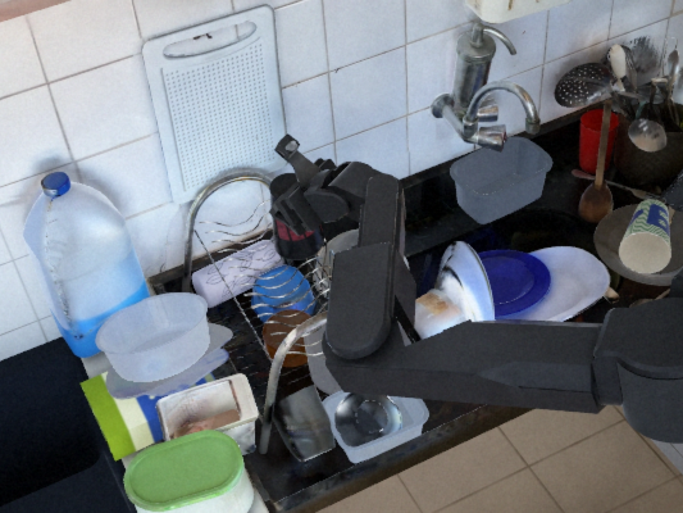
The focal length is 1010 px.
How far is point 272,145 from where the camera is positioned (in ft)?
5.806

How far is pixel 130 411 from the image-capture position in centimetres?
155.5

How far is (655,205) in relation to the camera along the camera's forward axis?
1.875 metres

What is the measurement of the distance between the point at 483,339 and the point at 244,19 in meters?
0.703

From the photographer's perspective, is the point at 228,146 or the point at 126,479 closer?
the point at 126,479

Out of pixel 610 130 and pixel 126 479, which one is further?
pixel 610 130

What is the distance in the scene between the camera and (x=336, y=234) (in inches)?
77.24

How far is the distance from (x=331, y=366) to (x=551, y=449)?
1493 mm

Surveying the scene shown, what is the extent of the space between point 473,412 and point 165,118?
0.688 meters

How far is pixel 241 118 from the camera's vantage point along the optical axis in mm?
1703

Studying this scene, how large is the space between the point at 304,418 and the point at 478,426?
291 millimetres

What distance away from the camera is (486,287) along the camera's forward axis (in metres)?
1.785

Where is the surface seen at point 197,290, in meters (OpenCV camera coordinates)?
(-0.260, 0.061, 1.824)

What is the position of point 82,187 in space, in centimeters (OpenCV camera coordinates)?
(-40.4, -10.7, 157.1)

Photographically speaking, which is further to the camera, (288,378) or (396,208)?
(288,378)

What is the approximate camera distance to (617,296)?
1791mm

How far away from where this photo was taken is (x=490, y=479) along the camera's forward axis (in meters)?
2.524
